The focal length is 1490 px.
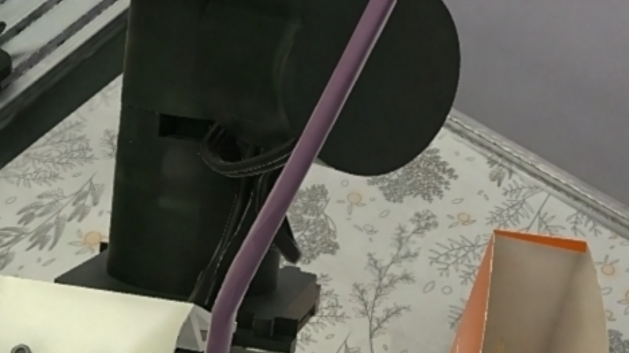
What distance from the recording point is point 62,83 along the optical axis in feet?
3.395

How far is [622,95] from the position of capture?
1006mm

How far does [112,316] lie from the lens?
403 mm

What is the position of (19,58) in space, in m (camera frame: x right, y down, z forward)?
(-0.206, -0.083, 1.032)

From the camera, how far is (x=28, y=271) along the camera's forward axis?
2.994ft

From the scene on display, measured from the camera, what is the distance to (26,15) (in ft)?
3.480

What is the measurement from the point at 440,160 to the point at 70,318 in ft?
2.052

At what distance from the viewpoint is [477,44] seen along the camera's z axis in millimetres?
1060

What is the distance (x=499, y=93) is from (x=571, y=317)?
0.940 feet

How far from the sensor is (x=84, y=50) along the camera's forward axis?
1.054m

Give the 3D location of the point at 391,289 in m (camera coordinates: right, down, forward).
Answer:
(0.048, 0.071, 0.932)

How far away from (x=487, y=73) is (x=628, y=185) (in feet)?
0.416

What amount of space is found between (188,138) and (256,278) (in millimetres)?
50

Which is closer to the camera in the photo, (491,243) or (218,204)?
(218,204)

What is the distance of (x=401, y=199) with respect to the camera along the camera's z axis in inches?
38.64

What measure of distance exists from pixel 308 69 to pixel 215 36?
0.042 metres

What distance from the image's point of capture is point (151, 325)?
1.316ft

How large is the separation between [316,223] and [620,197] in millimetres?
240

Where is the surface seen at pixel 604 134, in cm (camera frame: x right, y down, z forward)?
(19.9, -2.9, 103.8)
